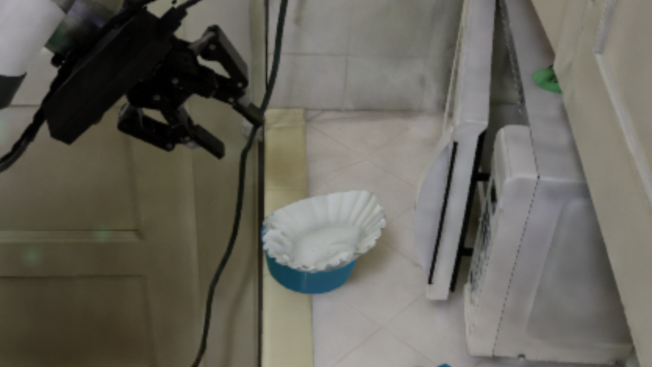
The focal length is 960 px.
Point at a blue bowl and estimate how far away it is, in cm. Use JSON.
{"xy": [327, 280], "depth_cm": 106.6}
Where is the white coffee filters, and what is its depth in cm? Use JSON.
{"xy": [319, 238], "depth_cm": 110.1}
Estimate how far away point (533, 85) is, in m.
0.950
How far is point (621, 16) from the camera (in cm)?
67.5
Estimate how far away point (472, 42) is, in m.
1.006
